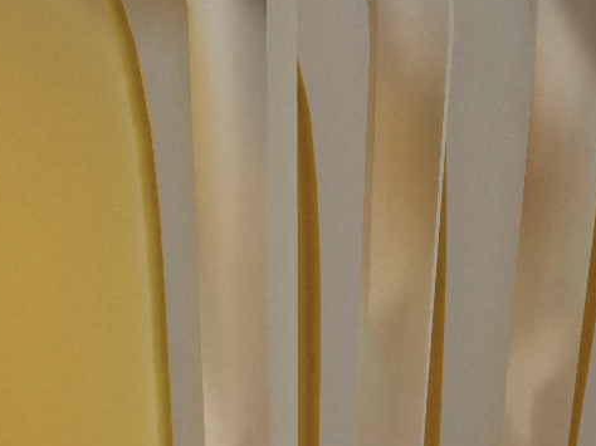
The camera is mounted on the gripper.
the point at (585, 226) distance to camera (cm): 11.4
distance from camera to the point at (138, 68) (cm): 10.2
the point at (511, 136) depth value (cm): 13.7
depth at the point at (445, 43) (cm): 10.1
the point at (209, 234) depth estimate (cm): 10.0
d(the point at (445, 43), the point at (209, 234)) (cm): 2.1
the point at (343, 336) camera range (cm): 14.5
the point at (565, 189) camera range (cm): 11.3
